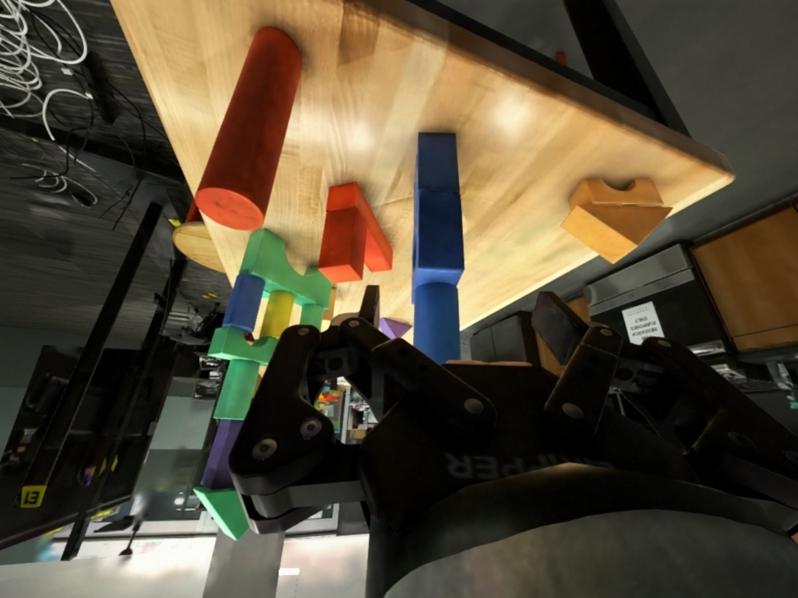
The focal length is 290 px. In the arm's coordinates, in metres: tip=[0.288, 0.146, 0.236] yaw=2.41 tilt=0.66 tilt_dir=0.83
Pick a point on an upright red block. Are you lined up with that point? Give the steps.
Upright red block: at (348, 223)
Spot straight below the gripper: (443, 91)
Offset right in the picture: about -0.090 m
Offset up in the picture: about -0.106 m
Picture right, in the arm's axes = (cos(yaw), sin(yaw)) = (cos(2.41), sin(2.41)) = (-0.744, 0.668)
Picture up, in the arm's axes = (-sin(yaw), cos(yaw)) = (-0.668, -0.744)
Move = offset right * picture right + offset up * picture up = -0.090 * (-0.744, 0.668) + (-0.106) * (-0.668, -0.744) = (0.138, 0.019) m
Target = tip + move = (0.288, 0.146) + (0.138, 0.019) = (0.426, 0.165) m
Distance to move = sqrt(0.138^2 + 0.019^2) = 0.139 m
Lined up (within 0.02 m)? 0.139 >= 0.02, so no
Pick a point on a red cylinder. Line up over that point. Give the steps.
Red cylinder: at (258, 89)
Spot straight below the gripper: (443, 91)
Offset right in the picture: about -0.127 m
Offset up in the picture: about 0.037 m
Picture right, in the arm's axes = (cos(yaw), sin(yaw)) = (cos(2.41), sin(2.41)) = (-0.744, 0.668)
Picture up, in the arm's axes = (-sin(yaw), cos(yaw)) = (-0.668, -0.744)
Move = offset right * picture right + offset up * picture up = -0.127 * (-0.744, 0.668) + 0.037 * (-0.668, -0.744) = (0.070, -0.112) m
Target = tip + move = (0.288, 0.146) + (0.070, -0.112) = (0.358, 0.034) m
Distance to move = sqrt(0.070^2 + (-0.112)^2) = 0.132 m
Lined up before the move (within 0.02 m)? 0.132 >= 0.02, so no
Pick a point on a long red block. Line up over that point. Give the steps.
Long red block: at (373, 261)
Spot straight below the gripper: (443, 91)
Offset right in the picture: about -0.071 m
Offset up in the picture: about -0.221 m
Picture right, in the arm's axes = (cos(yaw), sin(yaw)) = (cos(2.41), sin(2.41)) = (-0.744, 0.668)
Picture up, in the arm's axes = (-sin(yaw), cos(yaw)) = (-0.668, -0.744)
Move = offset right * picture right + offset up * picture up = -0.071 * (-0.744, 0.668) + (-0.221) * (-0.668, -0.744) = (0.200, 0.117) m
Target = tip + move = (0.288, 0.146) + (0.200, 0.117) = (0.488, 0.263) m
Distance to move = sqrt(0.200^2 + 0.117^2) = 0.232 m
Lined up before the move (within 0.02 m)? 0.232 >= 0.02, so no
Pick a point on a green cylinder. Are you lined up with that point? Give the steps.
Green cylinder: at (243, 390)
Spot straight below the gripper: (443, 91)
Offset right in the picture: about -0.228 m
Offset up in the picture: about -0.243 m
Picture right, in the arm's axes = (cos(yaw), sin(yaw)) = (cos(2.41), sin(2.41)) = (-0.744, 0.668)
Picture up, in the arm's axes = (-sin(yaw), cos(yaw)) = (-0.668, -0.744)
Move = offset right * picture right + offset up * picture up = -0.228 * (-0.744, 0.668) + (-0.243) * (-0.668, -0.744) = (0.332, 0.028) m
Target = tip + move = (0.288, 0.146) + (0.332, 0.028) = (0.620, 0.174) m
Distance to move = sqrt(0.332^2 + 0.028^2) = 0.333 m
Lined up (within 0.02 m)? 0.333 >= 0.02, so no
